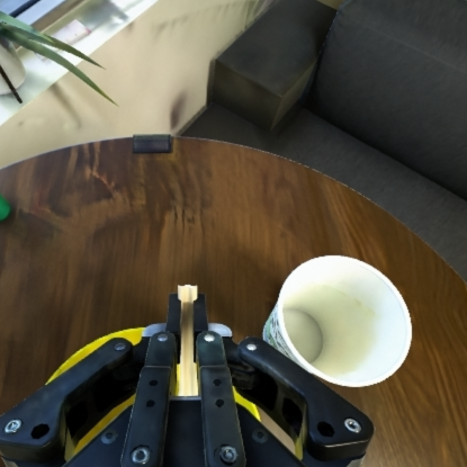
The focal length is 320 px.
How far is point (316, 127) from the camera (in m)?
1.235
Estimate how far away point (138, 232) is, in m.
0.358
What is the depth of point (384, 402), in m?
0.300
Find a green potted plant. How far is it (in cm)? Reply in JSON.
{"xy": [0, 69], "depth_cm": 59.8}
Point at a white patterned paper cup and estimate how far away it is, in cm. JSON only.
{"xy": [355, 303], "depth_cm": 25.8}
